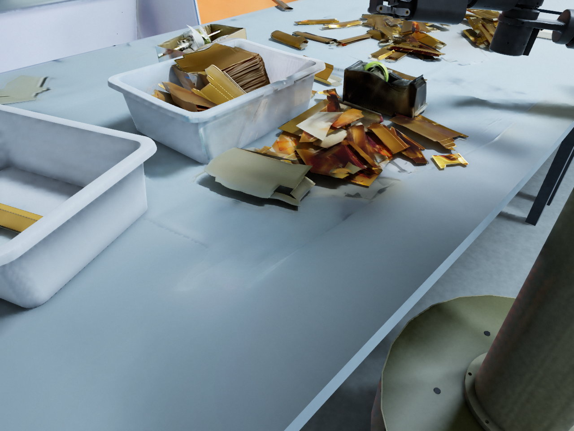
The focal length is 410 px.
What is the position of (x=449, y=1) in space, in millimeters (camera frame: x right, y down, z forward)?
(258, -340, 653)

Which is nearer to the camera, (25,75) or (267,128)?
(267,128)

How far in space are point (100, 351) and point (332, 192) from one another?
0.345 metres

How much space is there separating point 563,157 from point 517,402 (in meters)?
1.156

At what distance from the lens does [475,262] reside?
1.505 m

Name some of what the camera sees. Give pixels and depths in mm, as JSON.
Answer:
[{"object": "small yellow flattened carton", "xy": [447, 160], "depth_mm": 635}, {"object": "flattened brown carton", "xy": [432, 127], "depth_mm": 717}, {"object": "flattened grey carton", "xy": [260, 176], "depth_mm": 571}]

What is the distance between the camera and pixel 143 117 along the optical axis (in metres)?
0.679

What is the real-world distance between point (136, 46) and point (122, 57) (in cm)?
9.8

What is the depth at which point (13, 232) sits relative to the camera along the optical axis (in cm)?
50.8

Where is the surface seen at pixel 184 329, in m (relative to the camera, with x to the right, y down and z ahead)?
(-0.099, 0.110, 0.399)

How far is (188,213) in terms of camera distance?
1.774 feet

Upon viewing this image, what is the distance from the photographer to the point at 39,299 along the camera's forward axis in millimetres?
418

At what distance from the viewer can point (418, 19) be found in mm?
660

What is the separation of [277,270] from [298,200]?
124mm

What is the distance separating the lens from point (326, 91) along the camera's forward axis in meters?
0.803

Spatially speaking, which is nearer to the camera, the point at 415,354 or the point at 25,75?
the point at 415,354

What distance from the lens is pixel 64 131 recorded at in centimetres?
54.5

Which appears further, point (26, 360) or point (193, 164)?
point (193, 164)
